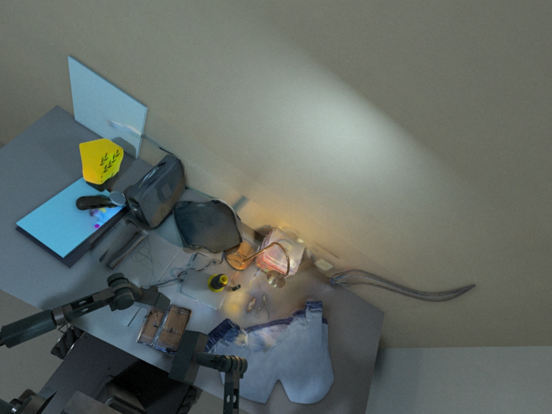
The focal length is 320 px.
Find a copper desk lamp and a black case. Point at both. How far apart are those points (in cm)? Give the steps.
Copper desk lamp: pixel (242, 248), depth ≈ 141.0 cm
Black case: pixel (160, 197), depth ≈ 123.2 cm
Gap in the image plane ≈ 37.0 cm
Depth gap = 141.0 − 123.2 = 17.8 cm
Distance = √(gap in the image plane² + depth gap²) = √(37.0² + 17.8²) = 41.1 cm
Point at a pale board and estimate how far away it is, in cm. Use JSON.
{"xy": [108, 112], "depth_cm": 117.9}
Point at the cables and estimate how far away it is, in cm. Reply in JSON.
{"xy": [462, 293], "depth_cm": 122.6}
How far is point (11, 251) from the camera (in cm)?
104.6
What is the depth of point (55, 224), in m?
1.10
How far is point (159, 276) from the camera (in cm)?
122.2
